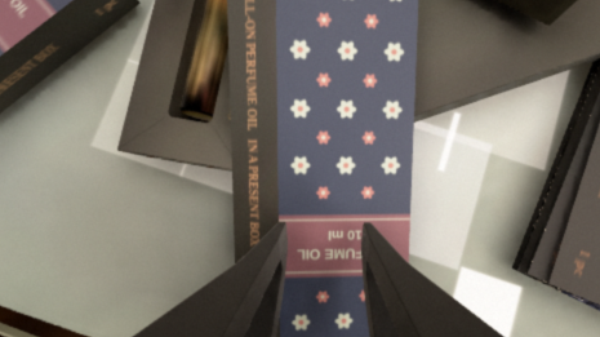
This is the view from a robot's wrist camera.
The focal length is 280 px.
Question: How far is it from the fingertips to the spot at pixel (594, 12)?
Answer: about 16.8 centimeters

Question: What distance is the spot at pixel (238, 69) from the robot's fingertips?
Answer: about 7.9 centimeters

Question: In the tool frame, what's the up-or-down component of the offset to the spot at pixel (329, 13) from the tool axis?
Answer: up 7.8 centimeters

Question: Which side of the fingers is the spot at pixel (329, 13) on, and how far over?
Answer: right 0.2 centimeters

Question: How far does the spot at pixel (329, 13) lie from the point of view of this shot?
Answer: about 11.5 centimeters

